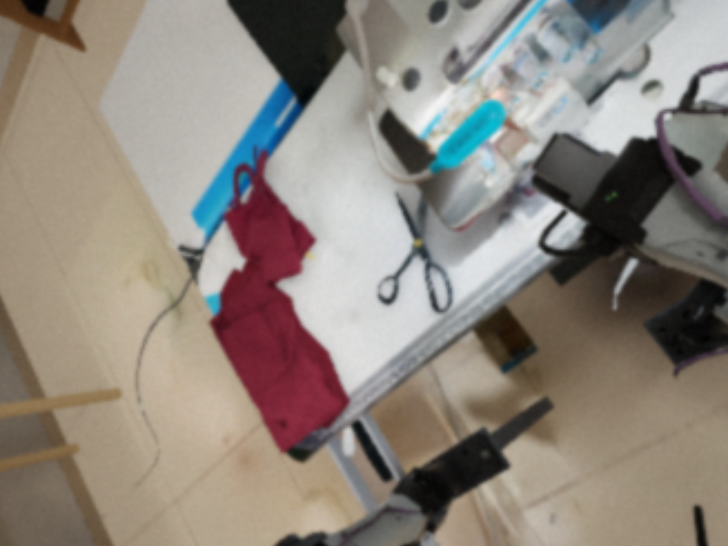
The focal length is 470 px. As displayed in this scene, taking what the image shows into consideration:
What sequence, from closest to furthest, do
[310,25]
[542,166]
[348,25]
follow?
[542,166] < [348,25] < [310,25]

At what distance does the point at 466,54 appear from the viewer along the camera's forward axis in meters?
0.55

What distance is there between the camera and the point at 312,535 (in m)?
0.48

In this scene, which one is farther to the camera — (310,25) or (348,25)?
(310,25)

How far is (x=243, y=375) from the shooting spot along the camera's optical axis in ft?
3.35

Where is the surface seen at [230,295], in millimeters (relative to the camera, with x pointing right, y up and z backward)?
(-293, -67, -1081)

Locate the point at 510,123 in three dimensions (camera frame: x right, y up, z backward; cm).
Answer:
(19.1, 17.9, -63.7)

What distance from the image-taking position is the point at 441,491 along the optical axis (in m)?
0.68

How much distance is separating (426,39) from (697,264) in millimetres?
390

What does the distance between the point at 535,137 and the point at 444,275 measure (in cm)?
24.5

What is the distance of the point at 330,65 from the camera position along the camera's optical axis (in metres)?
0.96

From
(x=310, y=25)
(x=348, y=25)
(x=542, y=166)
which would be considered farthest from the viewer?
(x=310, y=25)

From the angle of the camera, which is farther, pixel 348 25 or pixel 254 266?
pixel 254 266

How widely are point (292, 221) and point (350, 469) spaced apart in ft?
1.74

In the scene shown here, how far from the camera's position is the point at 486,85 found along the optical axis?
564mm

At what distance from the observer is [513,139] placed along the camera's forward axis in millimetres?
671

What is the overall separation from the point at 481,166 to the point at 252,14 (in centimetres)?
65.1

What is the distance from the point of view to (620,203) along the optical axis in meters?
0.35

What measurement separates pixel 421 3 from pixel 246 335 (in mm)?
700

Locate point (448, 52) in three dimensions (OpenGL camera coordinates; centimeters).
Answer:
(9.5, 22.4, -55.7)

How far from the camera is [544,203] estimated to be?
743 millimetres

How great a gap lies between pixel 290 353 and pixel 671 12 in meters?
0.80

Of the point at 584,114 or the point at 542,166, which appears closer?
the point at 542,166
